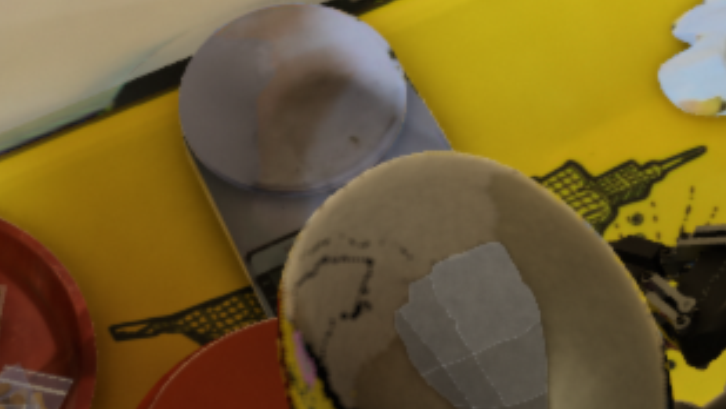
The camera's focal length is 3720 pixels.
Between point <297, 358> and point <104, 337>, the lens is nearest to point <297, 358>.
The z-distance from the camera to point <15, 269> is 2.39 metres.
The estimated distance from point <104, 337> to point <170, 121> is 0.17 metres.
